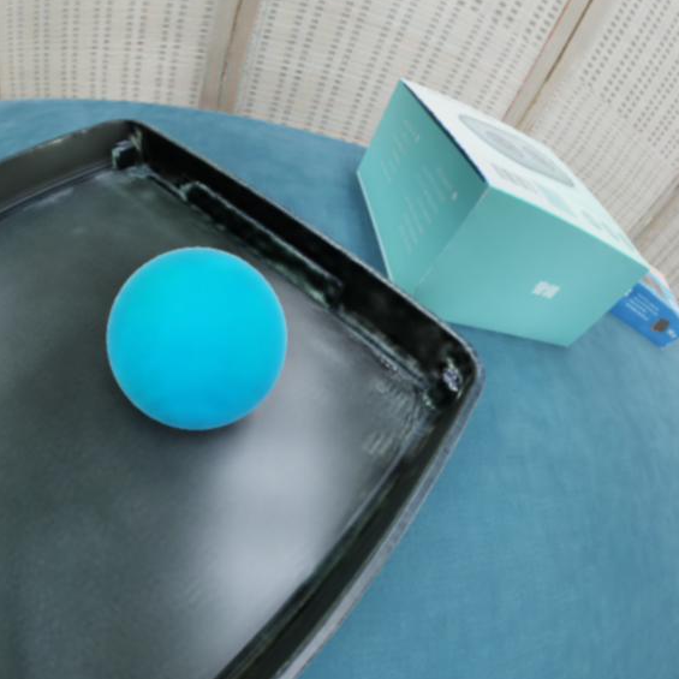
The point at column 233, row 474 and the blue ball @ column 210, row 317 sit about 6.8 cm from each other.
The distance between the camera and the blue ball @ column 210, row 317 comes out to 10.4 cm.
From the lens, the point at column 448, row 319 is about 24.0 cm away.
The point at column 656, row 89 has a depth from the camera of 47.3 cm.
